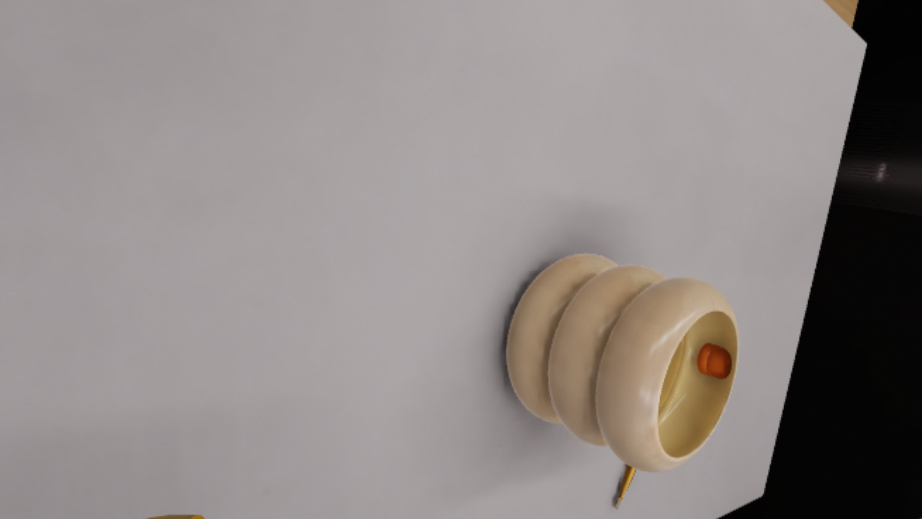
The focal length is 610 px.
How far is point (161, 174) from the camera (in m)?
0.217
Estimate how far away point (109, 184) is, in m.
0.207
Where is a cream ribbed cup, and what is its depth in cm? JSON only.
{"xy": [639, 391], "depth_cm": 28.4}
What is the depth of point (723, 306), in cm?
31.6
